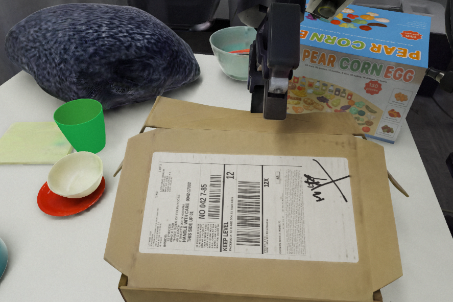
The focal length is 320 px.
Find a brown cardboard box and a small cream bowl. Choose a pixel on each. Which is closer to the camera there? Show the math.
Brown cardboard box: pixel (313, 240), depth ≈ 29.8 cm
Small cream bowl: pixel (88, 175), depth ≈ 52.5 cm
Depths: 29.8 < 52.5
Closer to the camera: brown cardboard box
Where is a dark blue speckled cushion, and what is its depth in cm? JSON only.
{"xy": [99, 51], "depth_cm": 56.5}
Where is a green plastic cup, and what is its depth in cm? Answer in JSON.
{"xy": [86, 117], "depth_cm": 58.9}
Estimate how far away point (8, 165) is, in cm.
55.4
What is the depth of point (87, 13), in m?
0.652
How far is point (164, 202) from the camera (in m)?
0.317
